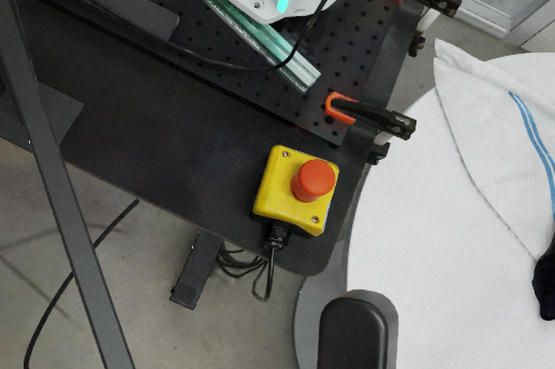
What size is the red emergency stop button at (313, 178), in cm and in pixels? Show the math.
Actual size ≈ 4.9 cm
Opposite edges: (291, 191), (332, 168)
Size in pixels = √((332 - 291)² + (191 - 168)²) = 47 px
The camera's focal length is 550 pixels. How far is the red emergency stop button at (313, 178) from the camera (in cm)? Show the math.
Distance from the camera = focal length · actual size / size in pixels = 550 · 4.9 / 47 = 57.3 cm
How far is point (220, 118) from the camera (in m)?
0.640
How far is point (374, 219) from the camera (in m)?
0.794
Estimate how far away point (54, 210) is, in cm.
33.1
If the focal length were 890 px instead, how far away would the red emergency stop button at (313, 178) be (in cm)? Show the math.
Distance from the camera = focal length · actual size / size in pixels = 890 · 4.9 / 47 = 92.8 cm
